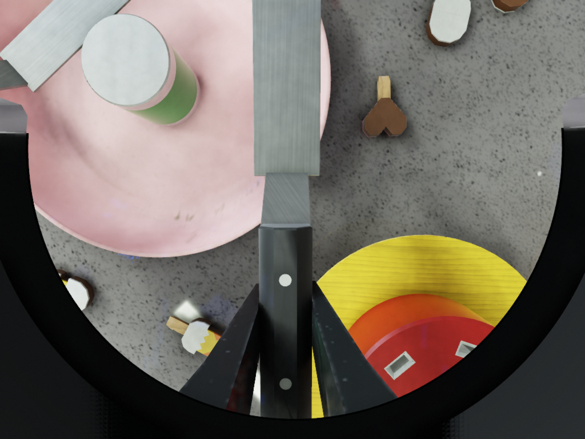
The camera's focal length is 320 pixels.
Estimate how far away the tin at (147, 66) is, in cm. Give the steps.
True size ≈ 4.6 cm
Edges: (106, 101), (172, 46)
Size in the image = √((172 − 106)² + (101 − 46)²) = 86 px
Distance from the camera = focal length × true size ÷ size in the image = 320 × 4.6 ÷ 86 = 17.1 cm
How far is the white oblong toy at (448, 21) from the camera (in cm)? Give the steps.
True size ≈ 2.7 cm
Edges: (427, 17), (467, 25)
Size in the image = √((467 − 427)² + (25 − 17)²) = 41 px
Distance from the camera = focal length × true size ÷ size in the image = 320 × 2.7 ÷ 41 = 21.1 cm
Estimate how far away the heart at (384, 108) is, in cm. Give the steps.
True size ≈ 3.8 cm
Edges: (384, 76), (384, 130)
Size in the image = 130 − 76 = 54 px
Distance from the camera = focal length × true size ÷ size in the image = 320 × 3.8 ÷ 54 = 22.5 cm
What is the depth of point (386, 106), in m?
0.231
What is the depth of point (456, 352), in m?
0.161
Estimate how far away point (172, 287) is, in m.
0.251
